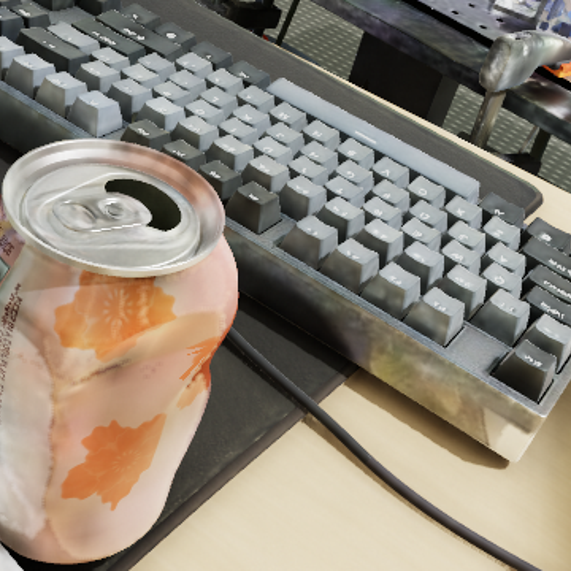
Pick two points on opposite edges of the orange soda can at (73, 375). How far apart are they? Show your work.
Real size ≈ 12.0 cm
Edge pixels: (17, 551), (147, 147)
Size in pixels = √((147 - 17)² + (551 - 147)²) = 424 px
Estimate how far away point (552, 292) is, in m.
0.40
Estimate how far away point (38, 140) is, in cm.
43.8
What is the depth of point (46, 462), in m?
0.26
